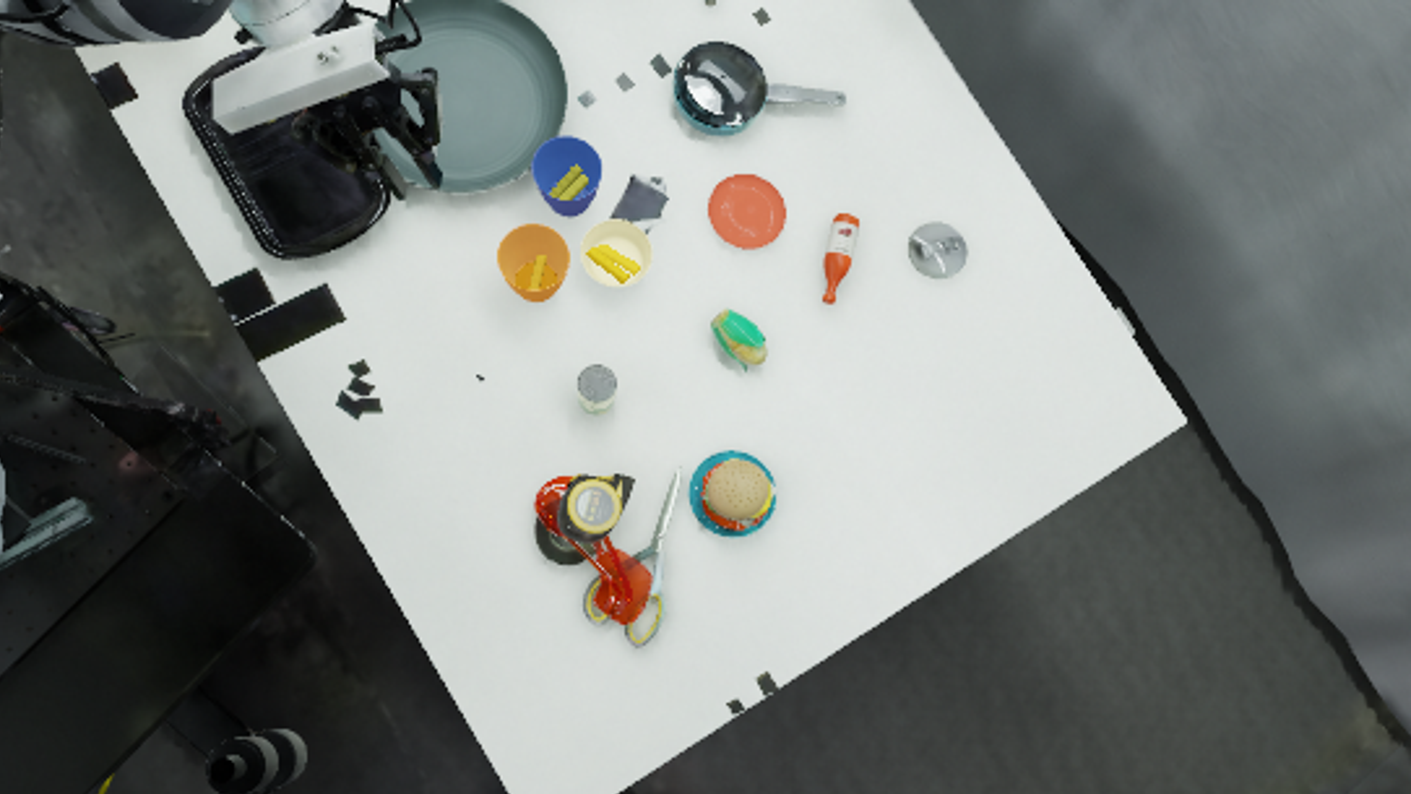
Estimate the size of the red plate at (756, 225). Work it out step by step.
True size: about 9.3 cm
Endpoints: (708, 212), (786, 212)
Apparent size = 786 - 708 = 78 px
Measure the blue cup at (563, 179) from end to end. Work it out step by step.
True size: about 8.5 cm
Endpoints: (553, 210), (577, 138)
Apparent size = sqrt((577 - 553)^2 + (210 - 138)^2) = 76 px
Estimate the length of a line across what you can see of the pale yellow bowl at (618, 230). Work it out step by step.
True size: about 8.3 cm
Endpoints: (580, 252), (652, 252)
Apparent size = 652 - 580 = 72 px
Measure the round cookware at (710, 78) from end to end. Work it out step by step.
True size: about 11.0 cm
Endpoints: (679, 63), (762, 104)
Apparent size = sqrt((762 - 679)^2 + (104 - 63)^2) = 93 px
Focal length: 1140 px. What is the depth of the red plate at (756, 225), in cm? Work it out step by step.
Depth = focal length * true size / apparent size = 1140 * 9.3 / 78 = 135.9 cm
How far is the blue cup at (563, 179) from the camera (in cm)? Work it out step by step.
Depth = focal length * true size / apparent size = 1140 * 8.5 / 76 = 127.5 cm
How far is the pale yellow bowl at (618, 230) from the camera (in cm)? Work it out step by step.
Depth = focal length * true size / apparent size = 1140 * 8.3 / 72 = 131.4 cm
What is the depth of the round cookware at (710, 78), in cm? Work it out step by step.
Depth = focal length * true size / apparent size = 1140 * 11.0 / 93 = 134.8 cm
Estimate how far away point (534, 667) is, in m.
1.239
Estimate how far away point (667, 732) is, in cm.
124.6
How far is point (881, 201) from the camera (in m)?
1.402
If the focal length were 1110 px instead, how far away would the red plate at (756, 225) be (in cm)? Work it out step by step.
Depth = focal length * true size / apparent size = 1110 * 9.3 / 78 = 132.3 cm
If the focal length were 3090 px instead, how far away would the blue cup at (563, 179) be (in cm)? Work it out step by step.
Depth = focal length * true size / apparent size = 3090 * 8.5 / 76 = 345.6 cm
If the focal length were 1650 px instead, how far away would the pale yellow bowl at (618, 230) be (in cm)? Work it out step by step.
Depth = focal length * true size / apparent size = 1650 * 8.3 / 72 = 190.2 cm
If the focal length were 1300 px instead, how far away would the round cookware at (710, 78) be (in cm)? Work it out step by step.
Depth = focal length * true size / apparent size = 1300 * 11.0 / 93 = 153.8 cm
